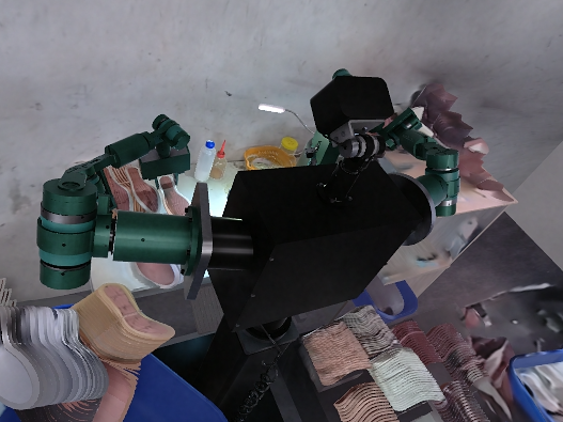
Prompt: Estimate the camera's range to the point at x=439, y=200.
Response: Approx. 39.3 inches

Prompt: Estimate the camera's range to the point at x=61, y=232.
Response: Approx. 23.5 inches

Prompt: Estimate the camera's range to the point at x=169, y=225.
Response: Approx. 26.0 inches

